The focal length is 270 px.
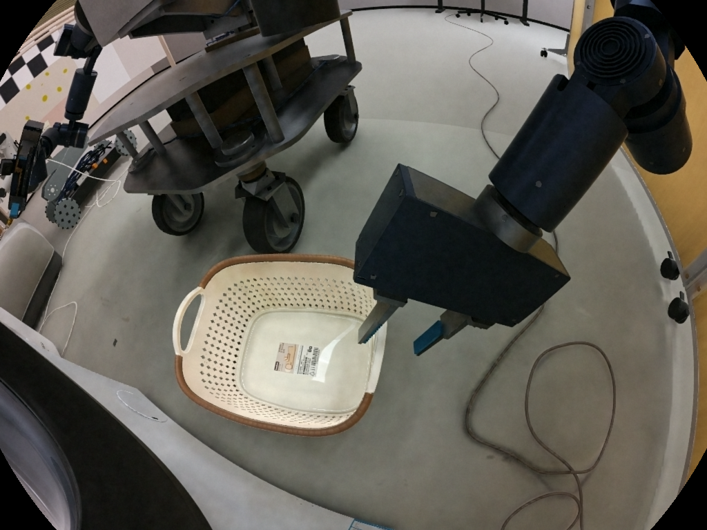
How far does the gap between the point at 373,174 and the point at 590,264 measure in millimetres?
571

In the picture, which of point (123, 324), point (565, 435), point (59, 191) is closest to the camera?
point (565, 435)

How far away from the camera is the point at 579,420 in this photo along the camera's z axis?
0.300 metres

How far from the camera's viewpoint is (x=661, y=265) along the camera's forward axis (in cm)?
37.8

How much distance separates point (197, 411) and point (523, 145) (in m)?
0.610

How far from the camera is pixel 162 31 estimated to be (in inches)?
12.32

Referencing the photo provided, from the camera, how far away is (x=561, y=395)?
334 millimetres

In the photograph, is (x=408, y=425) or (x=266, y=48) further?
(x=408, y=425)

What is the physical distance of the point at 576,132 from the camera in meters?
0.096

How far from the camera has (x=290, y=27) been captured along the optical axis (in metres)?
0.261

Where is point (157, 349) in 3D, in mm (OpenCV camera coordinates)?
(-458, 197, 505)

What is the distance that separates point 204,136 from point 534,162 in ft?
1.861

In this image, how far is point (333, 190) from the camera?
66.9 centimetres

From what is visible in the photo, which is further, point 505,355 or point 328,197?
point 328,197

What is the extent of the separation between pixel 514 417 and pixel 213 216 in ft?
2.762

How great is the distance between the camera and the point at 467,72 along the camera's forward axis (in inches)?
40.39

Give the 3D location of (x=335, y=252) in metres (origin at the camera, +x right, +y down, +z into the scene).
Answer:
(-0.036, -0.025, 0.564)
